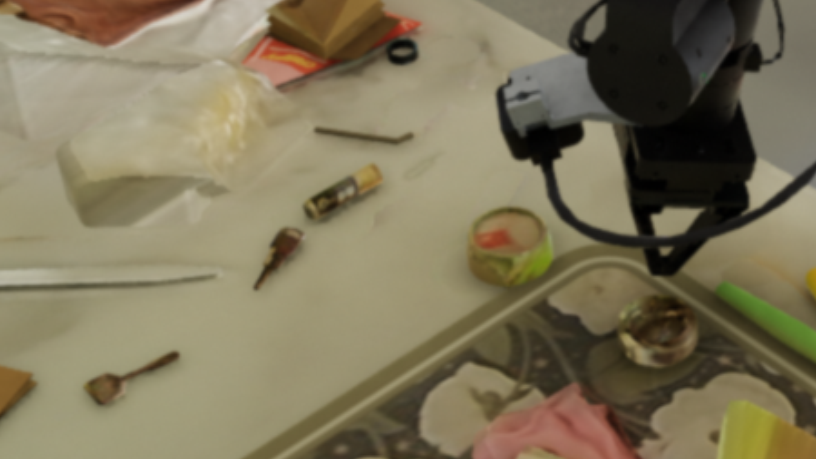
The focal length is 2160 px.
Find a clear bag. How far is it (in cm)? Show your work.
Location: (120, 169)
Edges: (146, 93), (211, 199)
Size in pixels = √((211 − 146)² + (199 − 93)²) = 124 px
Physical size ≈ 8.2 cm
Depth = focal length × physical size / size in pixels = 2160 × 8.2 / 124 = 142.8 cm
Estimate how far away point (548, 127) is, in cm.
116.8
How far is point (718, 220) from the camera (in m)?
1.185
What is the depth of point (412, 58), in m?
1.484
